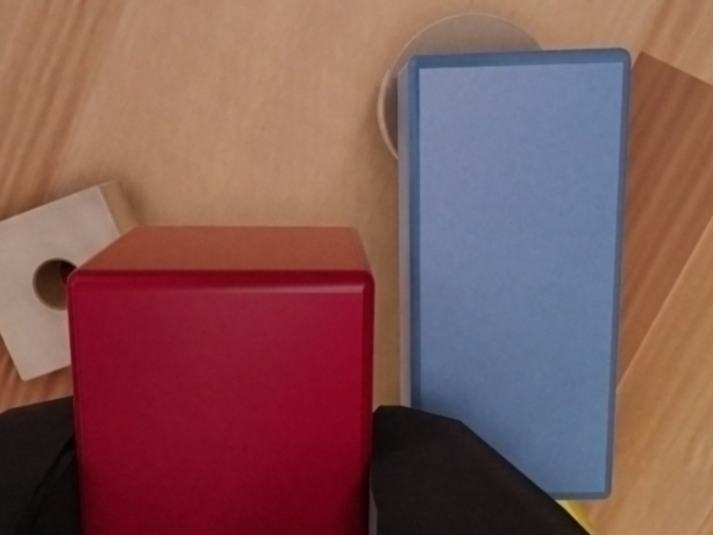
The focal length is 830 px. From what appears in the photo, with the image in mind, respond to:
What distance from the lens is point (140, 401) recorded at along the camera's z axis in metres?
0.078

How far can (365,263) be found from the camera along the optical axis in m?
0.082

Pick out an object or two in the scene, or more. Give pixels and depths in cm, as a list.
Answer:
- blue block [510, 351]: 10.9 cm

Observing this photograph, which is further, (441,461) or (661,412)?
(661,412)

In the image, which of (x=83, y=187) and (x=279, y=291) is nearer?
(x=279, y=291)

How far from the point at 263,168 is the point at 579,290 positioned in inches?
2.97

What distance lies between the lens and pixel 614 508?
0.175 meters

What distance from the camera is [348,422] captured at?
0.080 meters

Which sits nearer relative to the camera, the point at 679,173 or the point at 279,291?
the point at 279,291

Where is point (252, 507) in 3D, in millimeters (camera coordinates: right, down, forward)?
(-10, 24, 81)

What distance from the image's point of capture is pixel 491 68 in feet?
0.338

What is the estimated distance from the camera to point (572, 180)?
4.15 inches

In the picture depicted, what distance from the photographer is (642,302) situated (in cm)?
16.8

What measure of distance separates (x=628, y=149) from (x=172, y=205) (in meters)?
0.089

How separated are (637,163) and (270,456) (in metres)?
0.111

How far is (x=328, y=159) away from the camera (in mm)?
162

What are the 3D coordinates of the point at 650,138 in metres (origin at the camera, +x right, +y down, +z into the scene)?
(0.056, -0.025, 0.162)

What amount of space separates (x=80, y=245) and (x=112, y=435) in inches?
3.13
